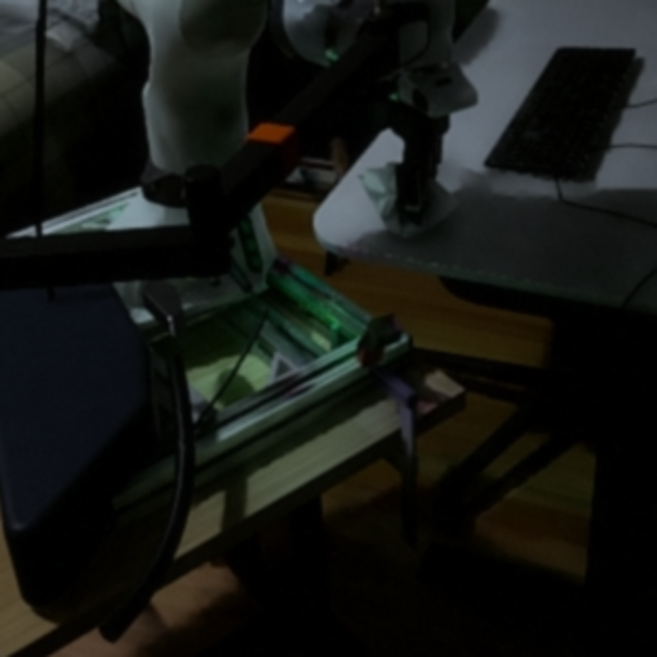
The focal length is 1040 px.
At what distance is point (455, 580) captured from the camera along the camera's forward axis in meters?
1.772

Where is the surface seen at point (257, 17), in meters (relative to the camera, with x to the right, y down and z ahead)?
(-0.067, -0.294, 0.959)

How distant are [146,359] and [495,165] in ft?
2.113

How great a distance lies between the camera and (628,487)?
1.508 metres

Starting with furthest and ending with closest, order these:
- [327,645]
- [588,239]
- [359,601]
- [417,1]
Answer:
[359,601]
[327,645]
[588,239]
[417,1]

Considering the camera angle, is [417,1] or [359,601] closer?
[417,1]

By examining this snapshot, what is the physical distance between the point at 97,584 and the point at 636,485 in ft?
2.790

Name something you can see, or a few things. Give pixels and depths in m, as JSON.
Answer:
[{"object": "black keyboard", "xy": [554, 114], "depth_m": 1.551}]

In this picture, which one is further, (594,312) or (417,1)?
(594,312)

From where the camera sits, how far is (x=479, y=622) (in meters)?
1.742

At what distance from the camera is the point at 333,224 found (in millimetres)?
1380

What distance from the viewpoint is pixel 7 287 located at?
2.011 feet

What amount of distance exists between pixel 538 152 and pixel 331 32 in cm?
46.3

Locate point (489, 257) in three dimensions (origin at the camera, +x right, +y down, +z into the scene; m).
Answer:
(0.200, -0.089, 1.294)

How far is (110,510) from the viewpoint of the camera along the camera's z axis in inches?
37.61

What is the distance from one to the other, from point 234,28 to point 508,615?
1152 mm

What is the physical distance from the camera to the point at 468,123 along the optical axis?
159.3 centimetres

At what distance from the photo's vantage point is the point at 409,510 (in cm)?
112.5
